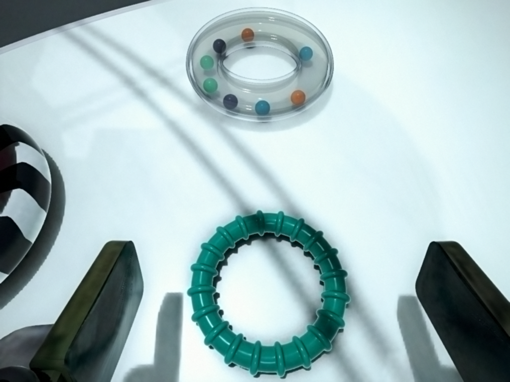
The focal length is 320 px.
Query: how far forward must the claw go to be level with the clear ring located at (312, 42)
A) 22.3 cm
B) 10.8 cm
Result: B)
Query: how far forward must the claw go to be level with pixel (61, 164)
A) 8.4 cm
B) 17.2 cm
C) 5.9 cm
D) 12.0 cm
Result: C)
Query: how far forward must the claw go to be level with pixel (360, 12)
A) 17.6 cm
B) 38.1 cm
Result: A)
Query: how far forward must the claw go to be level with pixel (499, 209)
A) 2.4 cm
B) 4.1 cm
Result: B)
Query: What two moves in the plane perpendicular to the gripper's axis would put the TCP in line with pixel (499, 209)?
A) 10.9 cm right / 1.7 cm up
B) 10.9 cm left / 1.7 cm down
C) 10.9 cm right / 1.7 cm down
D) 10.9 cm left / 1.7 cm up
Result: C)
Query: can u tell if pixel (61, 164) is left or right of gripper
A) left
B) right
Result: A)
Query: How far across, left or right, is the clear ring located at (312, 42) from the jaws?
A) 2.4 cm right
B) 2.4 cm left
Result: A)
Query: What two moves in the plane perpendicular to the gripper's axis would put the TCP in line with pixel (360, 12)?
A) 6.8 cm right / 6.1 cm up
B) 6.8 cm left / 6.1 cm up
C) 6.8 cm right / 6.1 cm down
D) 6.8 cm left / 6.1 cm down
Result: A)
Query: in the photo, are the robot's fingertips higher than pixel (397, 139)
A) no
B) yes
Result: A)
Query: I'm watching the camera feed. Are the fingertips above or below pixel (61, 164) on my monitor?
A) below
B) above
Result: A)
